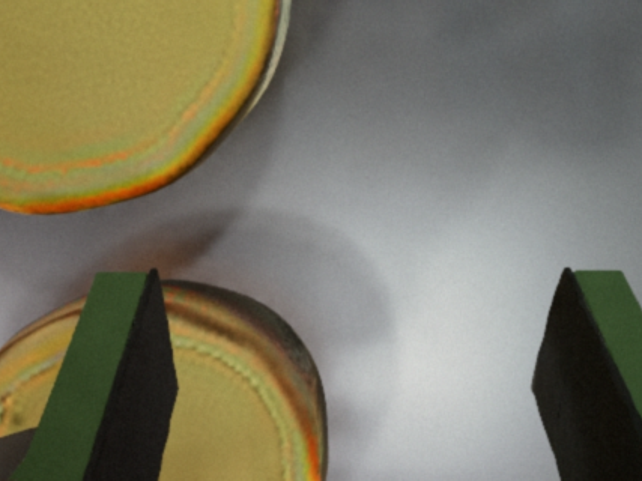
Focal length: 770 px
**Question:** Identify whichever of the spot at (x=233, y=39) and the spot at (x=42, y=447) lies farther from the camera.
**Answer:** The spot at (x=233, y=39) is farther.

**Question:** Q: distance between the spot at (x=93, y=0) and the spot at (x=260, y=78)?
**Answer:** Just about 3.8 cm.

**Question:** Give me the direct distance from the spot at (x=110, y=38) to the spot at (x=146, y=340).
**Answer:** The distance is about 8.3 cm.

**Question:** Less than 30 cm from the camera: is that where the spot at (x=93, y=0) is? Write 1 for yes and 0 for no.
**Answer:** 1

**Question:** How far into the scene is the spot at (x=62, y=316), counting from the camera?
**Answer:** Looks like 17.8 cm.

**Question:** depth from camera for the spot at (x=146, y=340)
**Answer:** Looks like 10.2 cm.

